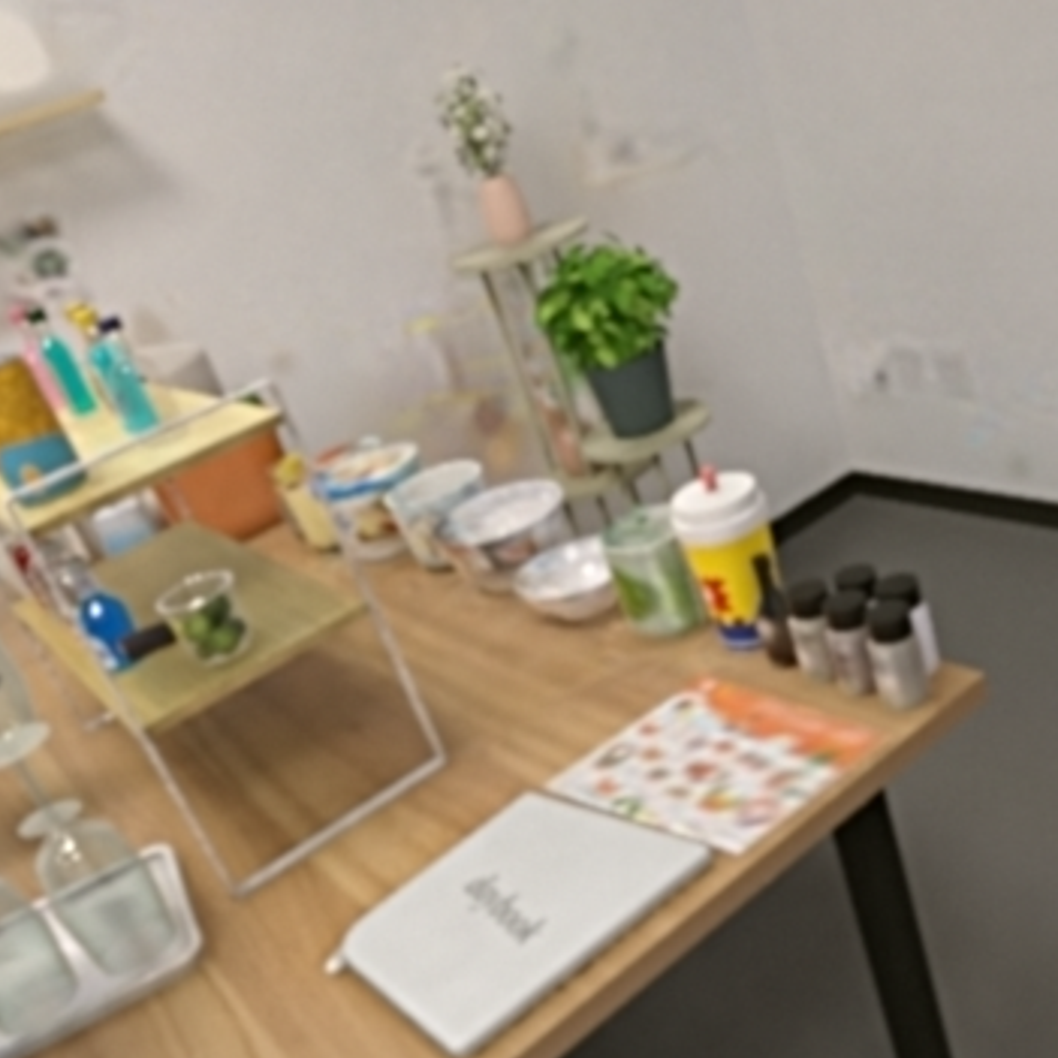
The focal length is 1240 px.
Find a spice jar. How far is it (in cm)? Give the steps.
Location: (899, 670)
Endpoints: (883, 600), (911, 711)
Size in the image = sqrt((911 - 883)^2 + (711 - 600)^2) = 114 px
Real size ≈ 9.2 cm
Distance = focal length * real size / size in the image = 1240 * 9.2 / 114 = 100.1 cm
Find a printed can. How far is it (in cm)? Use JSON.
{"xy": [4, 417], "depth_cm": 88.7}
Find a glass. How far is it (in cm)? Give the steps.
Location: (76, 851)
Endpoints: (10, 732), (146, 967)
Size in the image = sqrt((146 - 10)^2 + (967 - 732)^2) = 272 px
Real size ≈ 20.9 cm
Distance = focal length * real size / size in the image = 1240 * 20.9 / 272 = 95.3 cm
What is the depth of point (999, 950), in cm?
175.9
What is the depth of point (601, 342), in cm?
223.3
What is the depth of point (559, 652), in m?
1.24
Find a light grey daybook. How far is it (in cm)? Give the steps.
Location: (522, 941)
Endpoints: (392, 1006), (625, 820)
Size in the image = sqrt((625 - 392)^2 + (1006 - 820)^2) = 298 px
Real size ≈ 21.5 cm
Distance = focal length * real size / size in the image = 1240 * 21.5 / 298 = 89.5 cm
